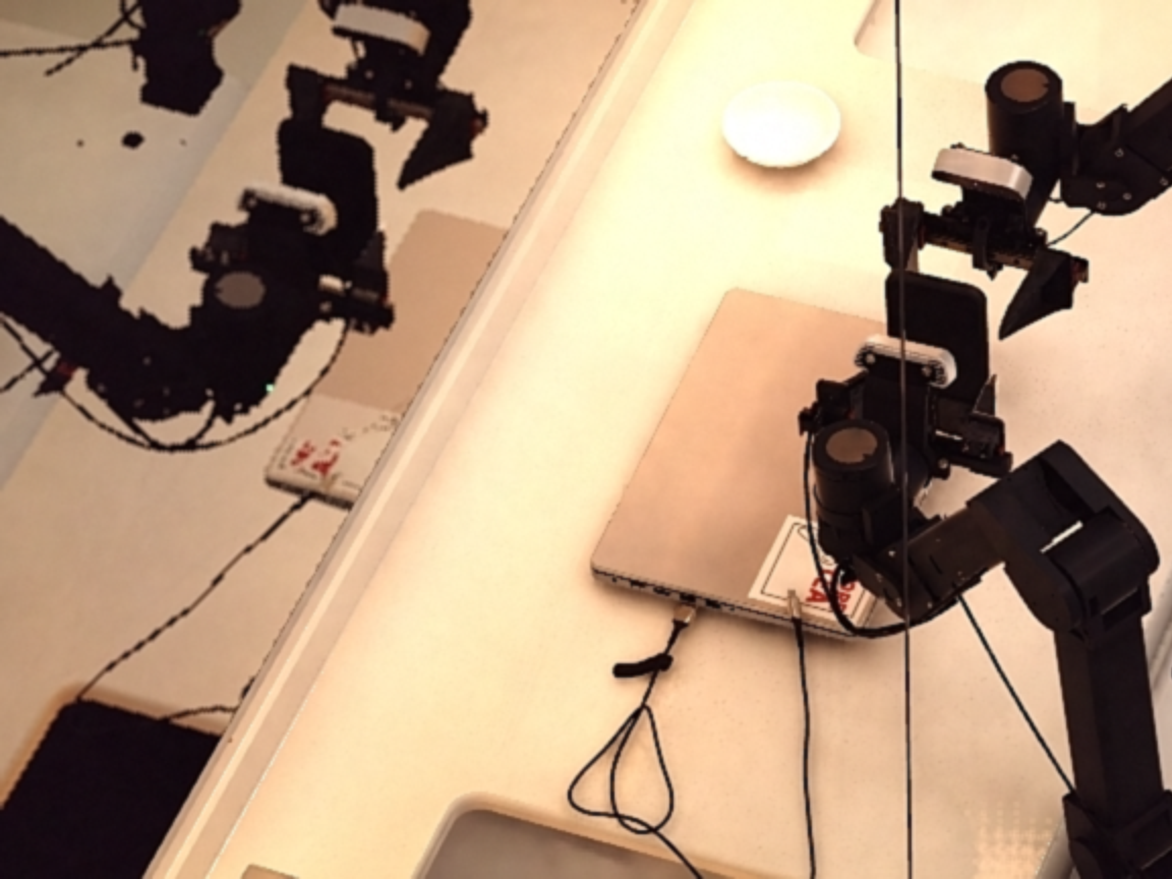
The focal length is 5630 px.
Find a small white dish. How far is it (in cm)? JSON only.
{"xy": [798, 116], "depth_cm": 476.8}
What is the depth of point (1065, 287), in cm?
439.8
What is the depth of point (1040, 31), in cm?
486.9
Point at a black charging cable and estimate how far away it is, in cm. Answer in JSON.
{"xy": [686, 617], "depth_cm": 438.6}
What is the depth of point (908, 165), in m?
4.74
